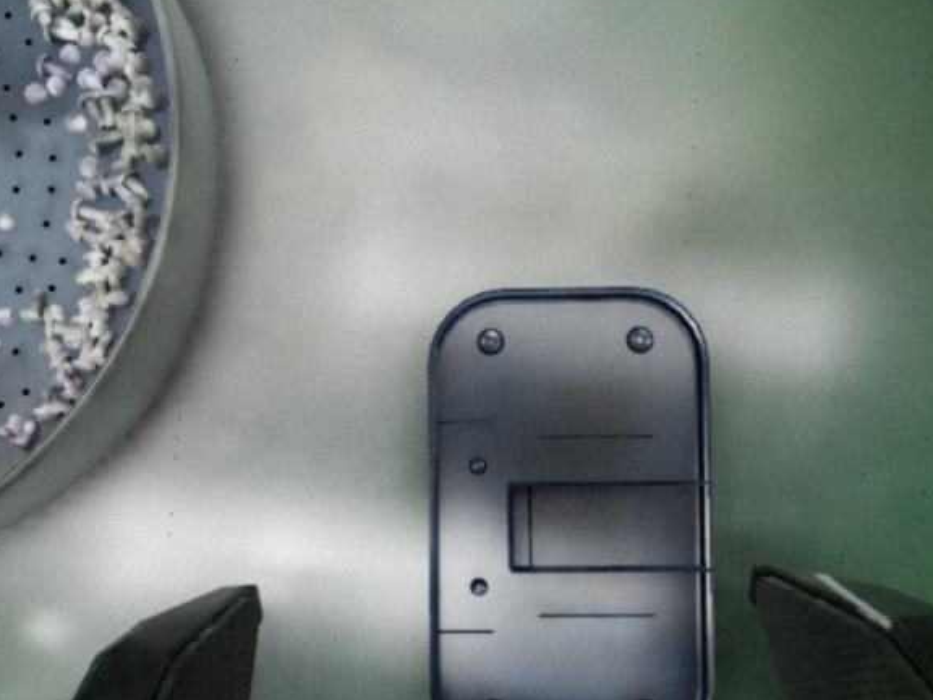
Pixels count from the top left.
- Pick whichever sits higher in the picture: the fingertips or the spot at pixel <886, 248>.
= the spot at pixel <886, 248>
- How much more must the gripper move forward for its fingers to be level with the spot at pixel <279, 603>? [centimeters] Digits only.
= 1.1
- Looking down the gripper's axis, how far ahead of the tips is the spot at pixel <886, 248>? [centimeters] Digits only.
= 3.5
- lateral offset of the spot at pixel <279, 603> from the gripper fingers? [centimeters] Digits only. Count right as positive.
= -3.3
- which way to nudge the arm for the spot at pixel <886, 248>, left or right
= right
